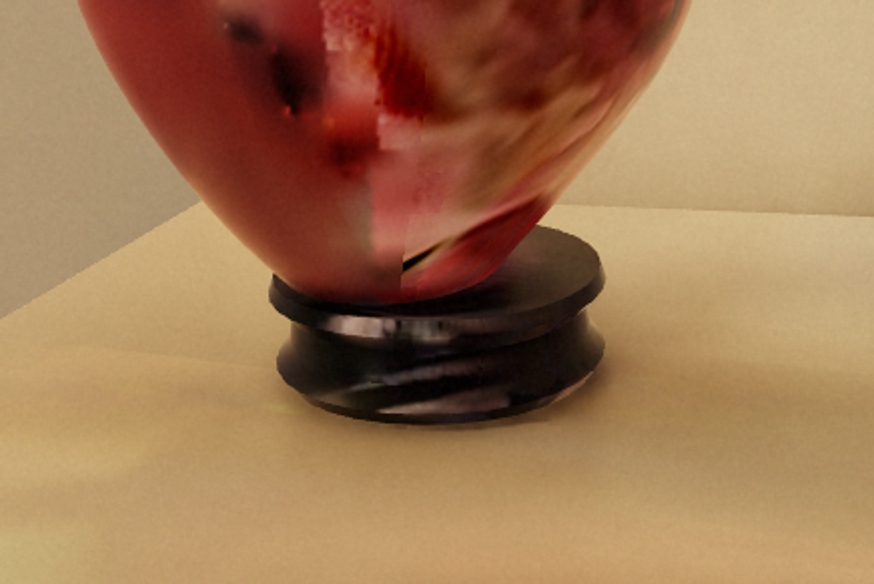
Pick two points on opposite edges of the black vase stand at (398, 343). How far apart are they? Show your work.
True span ≈ 12.3 cm
Edge pixels: (276, 366), (586, 309)
Span in the image = sqrt((586 - 276)^2 + (366 - 309)^2) = 315 px
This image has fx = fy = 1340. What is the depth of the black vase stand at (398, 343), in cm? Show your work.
Depth = focal length * true span / span in the image = 1340 * 12.3 / 315 = 52.3 cm
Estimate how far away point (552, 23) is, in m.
0.41
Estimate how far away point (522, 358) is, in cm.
49.1
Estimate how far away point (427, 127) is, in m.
0.41
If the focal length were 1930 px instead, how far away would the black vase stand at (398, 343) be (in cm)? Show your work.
Depth = focal length * true span / span in the image = 1930 * 12.3 / 315 = 75.4 cm
